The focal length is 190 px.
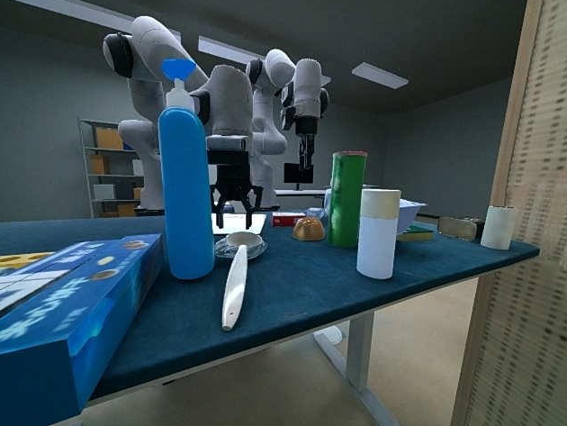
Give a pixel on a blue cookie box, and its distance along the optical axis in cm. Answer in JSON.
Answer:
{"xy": [74, 321], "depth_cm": 12.0}

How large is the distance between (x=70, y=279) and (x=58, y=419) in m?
0.102

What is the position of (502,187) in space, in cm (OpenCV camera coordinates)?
(62.0, -7.3, 53.7)

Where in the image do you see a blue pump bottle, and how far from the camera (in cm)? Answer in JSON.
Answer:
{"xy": [185, 235], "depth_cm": 25.7}

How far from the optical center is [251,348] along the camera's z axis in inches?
7.39

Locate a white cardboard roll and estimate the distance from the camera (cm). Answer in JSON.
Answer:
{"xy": [497, 215], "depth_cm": 43.0}

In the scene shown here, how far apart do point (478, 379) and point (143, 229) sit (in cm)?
112.5

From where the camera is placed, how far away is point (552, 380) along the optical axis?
0.465m

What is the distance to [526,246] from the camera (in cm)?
45.9

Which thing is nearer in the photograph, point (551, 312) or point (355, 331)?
point (551, 312)

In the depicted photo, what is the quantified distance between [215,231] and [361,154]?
405mm

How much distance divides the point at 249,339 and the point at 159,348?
0.247ft

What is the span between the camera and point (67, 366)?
0.110 m

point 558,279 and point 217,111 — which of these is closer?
point 217,111

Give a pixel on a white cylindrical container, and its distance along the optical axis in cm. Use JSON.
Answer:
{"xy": [378, 265], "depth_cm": 28.3}

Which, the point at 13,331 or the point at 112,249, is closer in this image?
the point at 13,331

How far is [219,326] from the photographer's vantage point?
7.41 inches

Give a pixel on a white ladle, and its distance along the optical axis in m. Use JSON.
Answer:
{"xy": [239, 240], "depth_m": 0.388}

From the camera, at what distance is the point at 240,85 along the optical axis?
383 mm

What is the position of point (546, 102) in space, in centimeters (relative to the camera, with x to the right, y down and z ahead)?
(63.9, -27.0, 46.0)

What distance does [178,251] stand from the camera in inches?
10.25

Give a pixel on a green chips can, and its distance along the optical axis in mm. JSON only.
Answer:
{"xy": [349, 171], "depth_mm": 394}

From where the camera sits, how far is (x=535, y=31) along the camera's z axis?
0.470m
